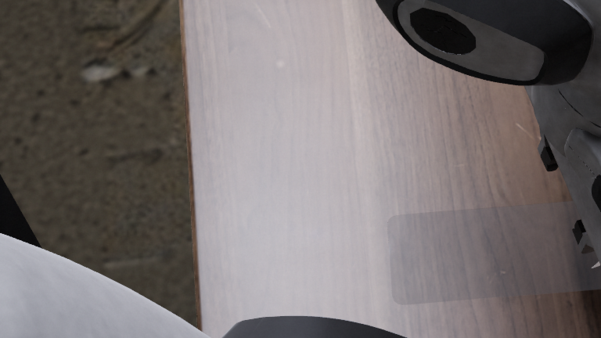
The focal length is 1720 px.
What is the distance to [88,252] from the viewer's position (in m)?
2.053

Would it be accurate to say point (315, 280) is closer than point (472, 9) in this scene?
No

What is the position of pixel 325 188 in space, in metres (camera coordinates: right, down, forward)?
(0.015, 0.013, 1.079)

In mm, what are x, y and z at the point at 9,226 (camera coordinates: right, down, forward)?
(-269, 53, 1593)

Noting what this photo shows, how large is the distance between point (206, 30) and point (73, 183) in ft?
3.233

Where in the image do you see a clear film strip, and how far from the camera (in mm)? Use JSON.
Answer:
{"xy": [454, 237], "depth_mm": 1050}

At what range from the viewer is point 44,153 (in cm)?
212.3

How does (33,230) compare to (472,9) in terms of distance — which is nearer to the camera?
(472,9)

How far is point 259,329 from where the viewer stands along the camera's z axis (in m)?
0.535

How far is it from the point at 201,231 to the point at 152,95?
1.086m

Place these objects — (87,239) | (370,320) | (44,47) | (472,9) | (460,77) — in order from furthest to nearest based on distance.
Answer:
(44,47), (87,239), (460,77), (370,320), (472,9)

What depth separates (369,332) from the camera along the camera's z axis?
0.541 m

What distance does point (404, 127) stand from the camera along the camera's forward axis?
43.05 inches

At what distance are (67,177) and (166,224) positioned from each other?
0.143m

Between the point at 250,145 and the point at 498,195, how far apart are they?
0.161 m

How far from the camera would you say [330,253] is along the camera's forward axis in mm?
1058

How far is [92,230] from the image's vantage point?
2.066 m

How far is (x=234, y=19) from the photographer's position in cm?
114.6
